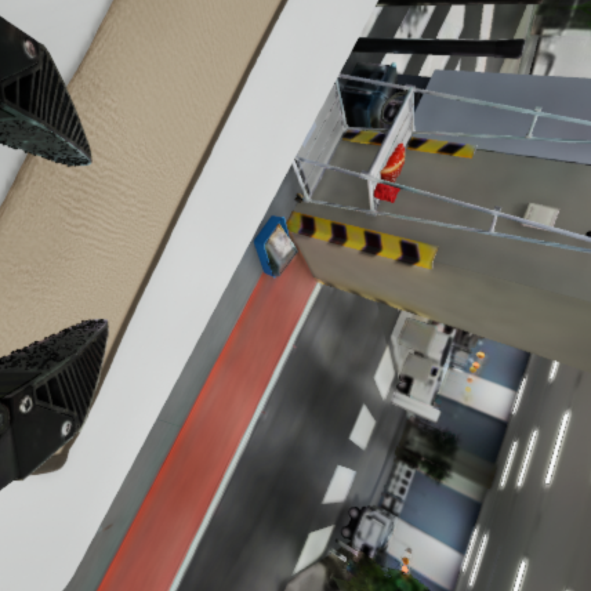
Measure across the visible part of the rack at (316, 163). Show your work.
Real size ≈ 58.8 cm
Edges: (479, 233), (502, 105)
Size in the image = √((502 − 479)² + (233 − 105)²) = 130 px
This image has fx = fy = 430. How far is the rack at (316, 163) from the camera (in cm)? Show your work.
Depth = focal length × real size ÷ size in the image = 430 × 58.8 ÷ 130 = 194.5 cm
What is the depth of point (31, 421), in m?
0.12
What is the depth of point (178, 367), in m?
0.52
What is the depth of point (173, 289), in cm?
47.1
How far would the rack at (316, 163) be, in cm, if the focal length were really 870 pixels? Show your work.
Depth = focal length × real size ÷ size in the image = 870 × 58.8 ÷ 130 = 393.5 cm
